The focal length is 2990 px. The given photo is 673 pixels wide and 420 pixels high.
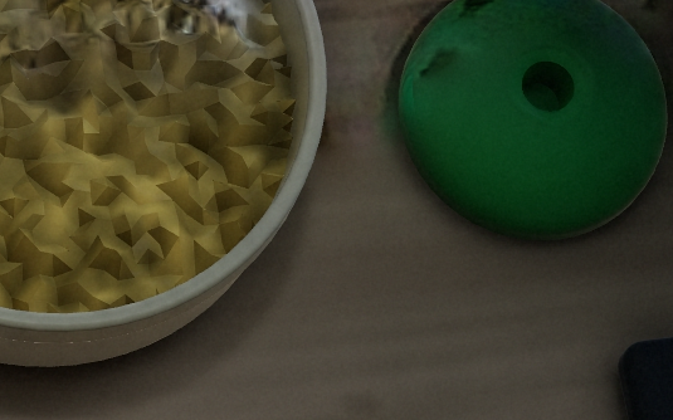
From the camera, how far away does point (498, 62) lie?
0.400 metres

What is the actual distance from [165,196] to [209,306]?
0.054 feet

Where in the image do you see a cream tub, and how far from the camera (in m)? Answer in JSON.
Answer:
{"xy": [103, 176], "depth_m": 0.381}

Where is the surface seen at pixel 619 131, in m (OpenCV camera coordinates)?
(0.038, -0.011, 0.401)

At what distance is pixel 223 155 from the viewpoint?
38.6 centimetres

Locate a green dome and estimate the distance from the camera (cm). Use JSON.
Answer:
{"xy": [567, 155], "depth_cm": 39.8}

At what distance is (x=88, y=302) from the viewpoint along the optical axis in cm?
37.5

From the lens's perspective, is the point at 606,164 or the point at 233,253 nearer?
the point at 233,253

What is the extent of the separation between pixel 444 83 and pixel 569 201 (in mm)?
23

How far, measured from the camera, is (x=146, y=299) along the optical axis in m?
0.365

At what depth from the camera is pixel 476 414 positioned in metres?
0.396

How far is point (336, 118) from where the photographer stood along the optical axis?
0.406 m

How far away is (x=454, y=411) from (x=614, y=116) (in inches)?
1.78

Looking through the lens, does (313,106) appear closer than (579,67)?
Yes

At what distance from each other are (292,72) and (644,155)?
50 mm

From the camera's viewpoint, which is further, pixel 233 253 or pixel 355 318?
pixel 355 318

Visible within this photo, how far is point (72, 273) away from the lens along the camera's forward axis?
0.376 metres

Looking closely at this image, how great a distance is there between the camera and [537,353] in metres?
0.400

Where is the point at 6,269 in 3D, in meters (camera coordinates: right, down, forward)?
(-0.041, 0.008, 0.374)
